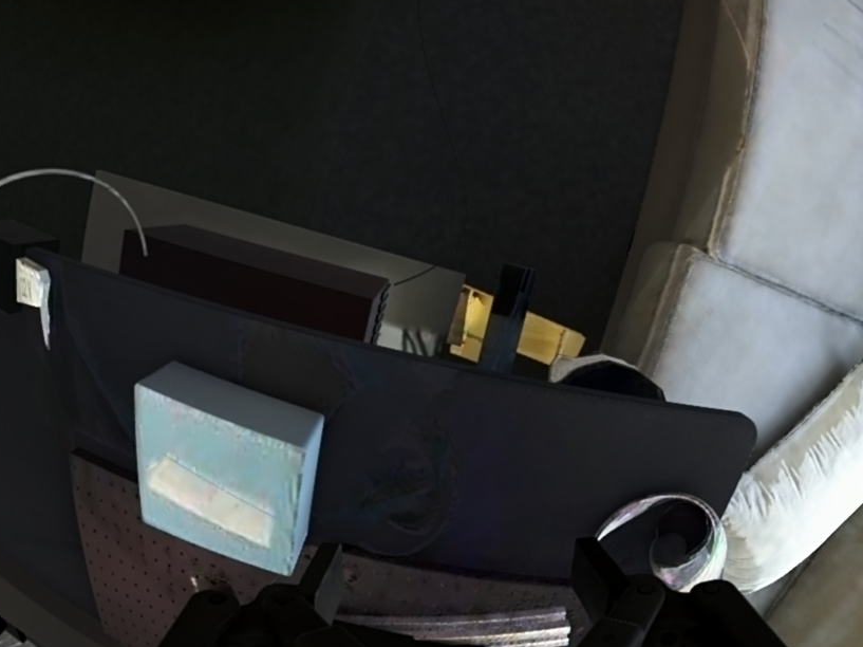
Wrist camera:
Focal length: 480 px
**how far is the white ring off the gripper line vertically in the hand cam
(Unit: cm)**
down by 7.6 cm

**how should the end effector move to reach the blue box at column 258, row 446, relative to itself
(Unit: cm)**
left by 10.9 cm / up by 1.4 cm / forward by 8.7 cm

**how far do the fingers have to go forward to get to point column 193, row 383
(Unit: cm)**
approx. 11.1 cm

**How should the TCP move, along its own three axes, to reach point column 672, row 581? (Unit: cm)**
right by 16.1 cm / down by 11.1 cm / forward by 12.1 cm

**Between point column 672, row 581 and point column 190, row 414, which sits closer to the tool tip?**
point column 190, row 414

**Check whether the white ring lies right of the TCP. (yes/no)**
yes

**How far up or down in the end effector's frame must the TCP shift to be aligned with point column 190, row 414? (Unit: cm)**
up by 2.9 cm

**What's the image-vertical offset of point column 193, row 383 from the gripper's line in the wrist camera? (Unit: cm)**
up by 4.4 cm

